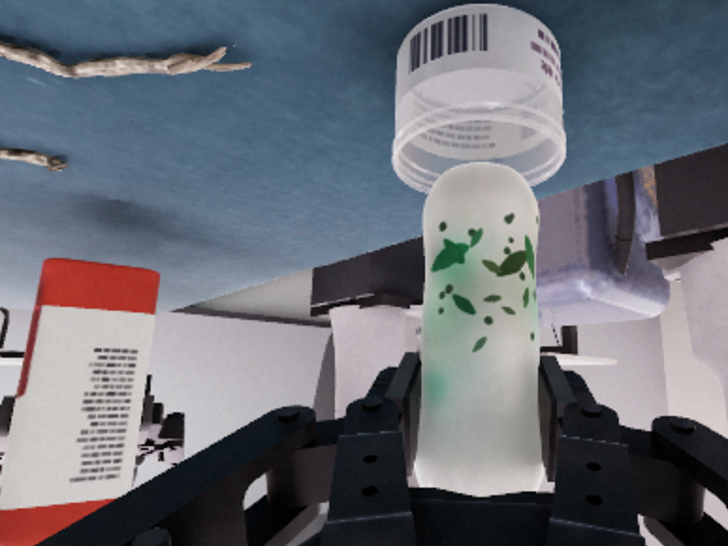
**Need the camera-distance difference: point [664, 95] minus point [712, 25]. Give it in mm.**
Roughly 35 mm

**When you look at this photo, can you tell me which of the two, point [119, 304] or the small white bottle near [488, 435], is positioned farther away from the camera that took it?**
Point [119, 304]

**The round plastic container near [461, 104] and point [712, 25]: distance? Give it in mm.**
Roughly 86 mm

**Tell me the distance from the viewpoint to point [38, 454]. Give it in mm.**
Roughly 277 mm

